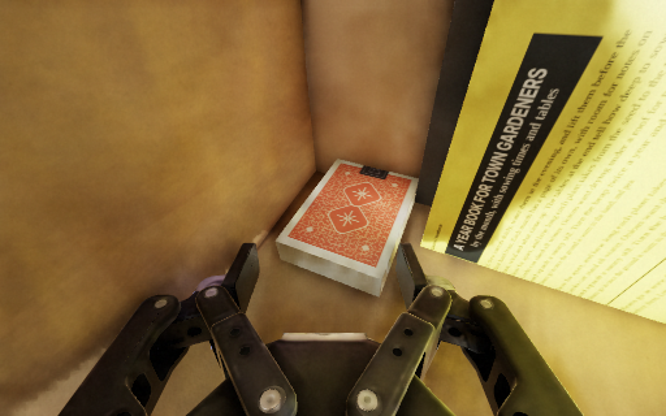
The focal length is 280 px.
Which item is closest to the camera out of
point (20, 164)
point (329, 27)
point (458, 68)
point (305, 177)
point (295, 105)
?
point (20, 164)

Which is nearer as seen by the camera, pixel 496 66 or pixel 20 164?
pixel 20 164

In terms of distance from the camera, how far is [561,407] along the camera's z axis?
7.6 centimetres

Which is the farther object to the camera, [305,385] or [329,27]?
[329,27]

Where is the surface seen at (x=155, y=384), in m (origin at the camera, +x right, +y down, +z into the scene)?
(-0.064, 0.063, 0.101)

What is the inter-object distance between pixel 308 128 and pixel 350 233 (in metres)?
0.091

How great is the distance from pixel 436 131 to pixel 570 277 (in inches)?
4.16

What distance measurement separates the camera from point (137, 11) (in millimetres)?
86

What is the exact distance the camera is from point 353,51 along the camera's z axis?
163mm

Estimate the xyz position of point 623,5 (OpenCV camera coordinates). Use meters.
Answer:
(0.087, -0.061, 0.084)

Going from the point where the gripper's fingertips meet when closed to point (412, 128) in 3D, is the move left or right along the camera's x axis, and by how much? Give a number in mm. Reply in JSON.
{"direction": "right", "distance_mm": 55}

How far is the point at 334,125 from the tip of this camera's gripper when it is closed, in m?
0.088

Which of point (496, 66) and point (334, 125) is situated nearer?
point (496, 66)

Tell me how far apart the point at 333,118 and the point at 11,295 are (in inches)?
6.88

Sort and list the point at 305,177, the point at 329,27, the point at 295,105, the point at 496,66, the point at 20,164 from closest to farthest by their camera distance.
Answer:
the point at 20,164, the point at 496,66, the point at 329,27, the point at 295,105, the point at 305,177

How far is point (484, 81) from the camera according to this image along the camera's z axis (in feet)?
0.365

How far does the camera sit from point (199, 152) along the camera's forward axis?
4.82 inches

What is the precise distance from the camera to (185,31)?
0.102m

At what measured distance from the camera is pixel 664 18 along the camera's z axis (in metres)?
0.082

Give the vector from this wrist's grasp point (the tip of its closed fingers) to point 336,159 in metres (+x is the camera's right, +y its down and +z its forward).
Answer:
(0.007, -0.062, 0.050)

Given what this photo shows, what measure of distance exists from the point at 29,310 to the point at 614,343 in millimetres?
235

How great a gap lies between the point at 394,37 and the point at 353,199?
3.76 inches

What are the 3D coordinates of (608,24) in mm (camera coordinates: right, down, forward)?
(86, -57, 88)

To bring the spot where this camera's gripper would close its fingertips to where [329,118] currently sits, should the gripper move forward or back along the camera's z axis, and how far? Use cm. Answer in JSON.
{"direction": "forward", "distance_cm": 2.7}

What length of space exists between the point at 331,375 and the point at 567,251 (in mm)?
134

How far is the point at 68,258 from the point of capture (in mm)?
87

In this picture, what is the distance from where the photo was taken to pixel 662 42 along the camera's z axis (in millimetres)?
85
